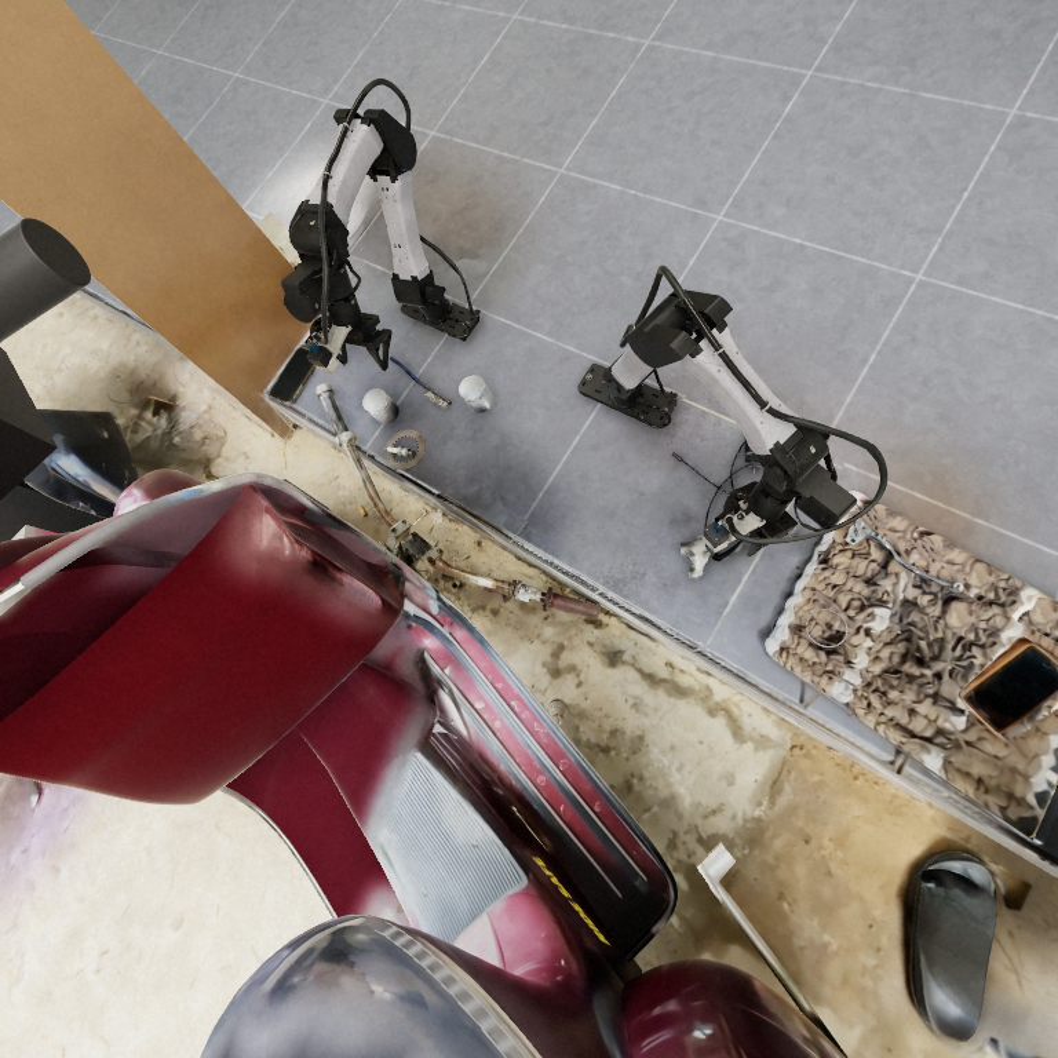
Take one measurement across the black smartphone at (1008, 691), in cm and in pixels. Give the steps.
Physical size ≈ 14.2 cm
Opposite edges: (981, 717), (1049, 654)
Apparent size = √((1049 - 981)² + (717 - 654)²) = 93 px
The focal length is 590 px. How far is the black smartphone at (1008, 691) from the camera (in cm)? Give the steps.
Depth = focal length · physical size / apparent size = 590 · 14.2 / 93 = 90.1 cm
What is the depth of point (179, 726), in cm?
70.2
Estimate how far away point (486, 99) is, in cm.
158.4
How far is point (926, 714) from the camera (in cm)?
91.6
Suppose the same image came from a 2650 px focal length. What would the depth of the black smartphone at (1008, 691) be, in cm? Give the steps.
Depth = focal length · physical size / apparent size = 2650 · 14.2 / 93 = 404.6 cm
